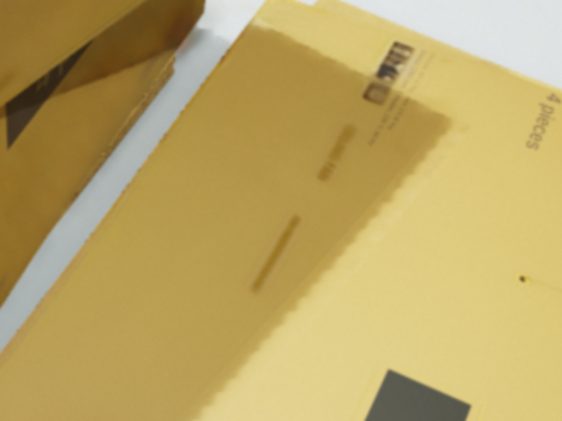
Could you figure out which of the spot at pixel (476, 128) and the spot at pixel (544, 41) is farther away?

spot at pixel (544, 41)

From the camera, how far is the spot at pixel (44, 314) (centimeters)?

94.1

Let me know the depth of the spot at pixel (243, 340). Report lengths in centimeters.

95.2

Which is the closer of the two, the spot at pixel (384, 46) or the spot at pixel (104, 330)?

spot at pixel (104, 330)

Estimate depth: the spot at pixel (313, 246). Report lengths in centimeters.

103.0

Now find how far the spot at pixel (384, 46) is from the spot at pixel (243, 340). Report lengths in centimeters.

40.9

